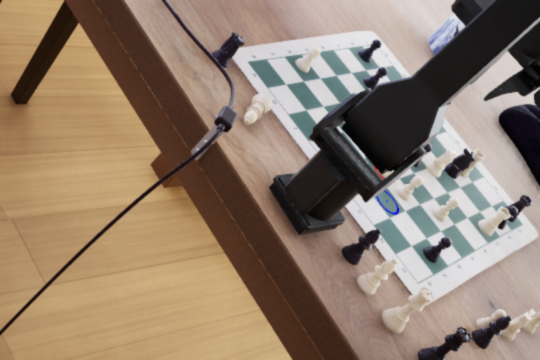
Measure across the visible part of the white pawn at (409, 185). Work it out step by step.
Physical size: about 3.3 cm
Edge pixels: (400, 197), (418, 175)
Apparent size = sqrt((418 - 400)^2 + (197 - 175)^2) = 28 px
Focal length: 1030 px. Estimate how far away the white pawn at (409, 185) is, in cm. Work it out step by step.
Depth = focal length * physical size / apparent size = 1030 * 3.3 / 28 = 121.4 cm
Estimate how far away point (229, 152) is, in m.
1.026
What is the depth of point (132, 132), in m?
2.240
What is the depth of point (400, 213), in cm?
115.0
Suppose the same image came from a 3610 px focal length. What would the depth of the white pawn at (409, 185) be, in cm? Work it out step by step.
Depth = focal length * physical size / apparent size = 3610 * 3.3 / 28 = 425.5 cm
